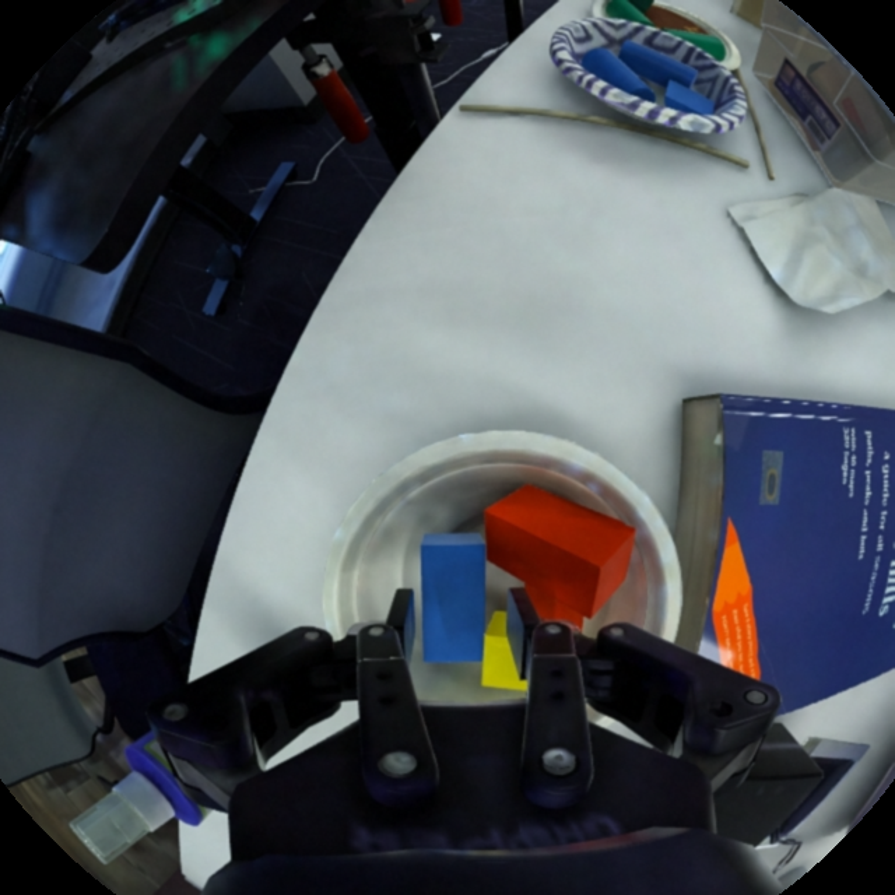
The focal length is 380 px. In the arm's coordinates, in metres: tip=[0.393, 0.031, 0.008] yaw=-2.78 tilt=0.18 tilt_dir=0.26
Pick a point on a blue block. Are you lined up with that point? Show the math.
Blue block: at (456, 586)
Where the gripper would land: (467, 591)
Error right in the picture ≈ -0.006 m
Error up in the picture ≈ 0.002 m
Picture right, in the arm's axes = (cos(yaw), sin(yaw)) = (cos(-2.78), sin(-2.78)) = (-0.935, -0.354)
Picture up, in the arm's axes = (-sin(yaw), cos(yaw)) = (0.354, -0.935)
Move = error right × picture right + error up × picture up = -0.006 × (-0.935, -0.354) + 0.002 × (0.354, -0.935) = (0.006, 0.000) m
New position = tip + move = (0.393, 0.031) + (0.006, 0.000) = (0.399, 0.031) m
Length of the move = √(0.006² + 0.000²) = 0.006 m
Lined up (within 0.02 m)? 0.006 < 0.02, so yes
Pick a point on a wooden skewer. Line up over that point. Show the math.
Wooden skewer: at (578, 116)
Where the gripper would land: (467, 591)
Error right in the picture ≈ 0.076 m
Error up in the picture ≈ 0.295 m
Picture right, in the arm's axes = (cos(yaw), sin(yaw)) = (cos(-2.78), sin(-2.78)) = (-0.935, -0.354)
Picture up, in the arm's axes = (-sin(yaw), cos(yaw)) = (0.354, -0.935)
Move = error right × picture right + error up × picture up = 0.076 × (-0.935, -0.354) + 0.295 × (0.354, -0.935) = (0.033, -0.303) m
New position = tip + move = (0.393, 0.031) + (0.033, -0.303) = (0.426, -0.272) m
Length of the move = √(0.033² + (-0.303)²) = 0.305 m
Lined up to begin with (within 0.02 m)? 0.305 ≥ 0.02, so no
